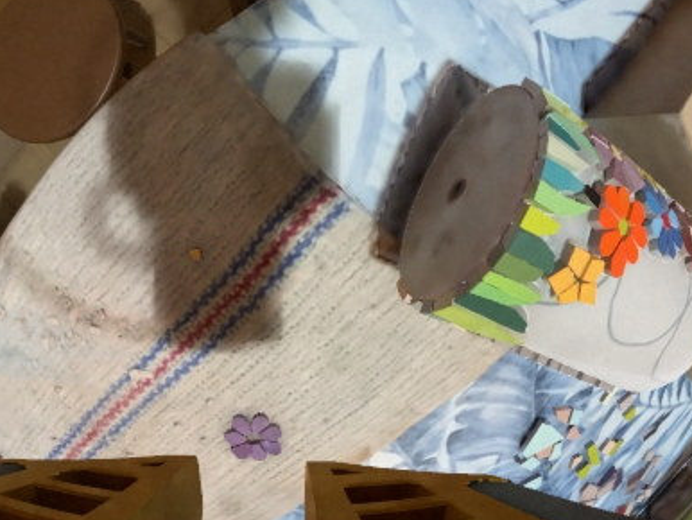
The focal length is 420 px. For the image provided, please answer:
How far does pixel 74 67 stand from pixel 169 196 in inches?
17.68

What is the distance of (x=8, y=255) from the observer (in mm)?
198

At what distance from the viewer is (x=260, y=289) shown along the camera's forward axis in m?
0.225

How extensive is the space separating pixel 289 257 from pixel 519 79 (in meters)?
0.171

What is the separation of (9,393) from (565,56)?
437 millimetres

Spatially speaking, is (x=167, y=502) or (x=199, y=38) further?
(x=199, y=38)

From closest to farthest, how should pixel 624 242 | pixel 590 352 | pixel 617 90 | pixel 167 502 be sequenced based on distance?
pixel 167 502 → pixel 624 242 → pixel 590 352 → pixel 617 90

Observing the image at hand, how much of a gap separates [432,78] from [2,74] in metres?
0.629

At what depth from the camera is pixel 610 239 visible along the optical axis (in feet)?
0.421

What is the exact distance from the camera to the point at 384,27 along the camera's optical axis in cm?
20.5

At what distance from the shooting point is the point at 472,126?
0.608 feet

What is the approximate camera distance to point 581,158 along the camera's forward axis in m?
0.133

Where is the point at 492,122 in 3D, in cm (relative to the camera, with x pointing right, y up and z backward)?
(6.4, 5.7, -16.7)

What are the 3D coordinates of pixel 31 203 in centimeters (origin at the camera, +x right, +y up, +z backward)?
(-18.1, 3.0, -19.4)

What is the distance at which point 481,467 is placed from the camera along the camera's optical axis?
0.288 metres

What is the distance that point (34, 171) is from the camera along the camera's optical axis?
2.863 ft

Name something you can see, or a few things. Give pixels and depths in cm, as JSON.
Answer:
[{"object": "mosaic covered cylinder", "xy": [560, 262], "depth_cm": 13.3}, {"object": "stool", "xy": [65, 61], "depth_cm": 45.4}]

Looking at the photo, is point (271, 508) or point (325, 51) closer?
point (325, 51)
